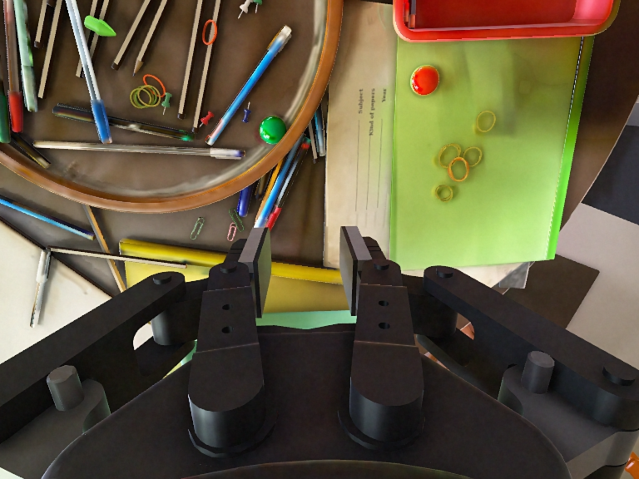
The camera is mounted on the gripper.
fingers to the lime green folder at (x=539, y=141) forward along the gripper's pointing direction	11.3 inches
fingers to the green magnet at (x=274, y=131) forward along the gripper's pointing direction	11.0 inches
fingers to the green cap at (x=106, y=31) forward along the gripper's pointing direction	10.8 inches
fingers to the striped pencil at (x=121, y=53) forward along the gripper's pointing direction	11.2 inches
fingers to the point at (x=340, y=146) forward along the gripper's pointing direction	11.6 inches
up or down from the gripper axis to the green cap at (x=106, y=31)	up
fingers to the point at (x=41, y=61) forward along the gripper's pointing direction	11.5 inches
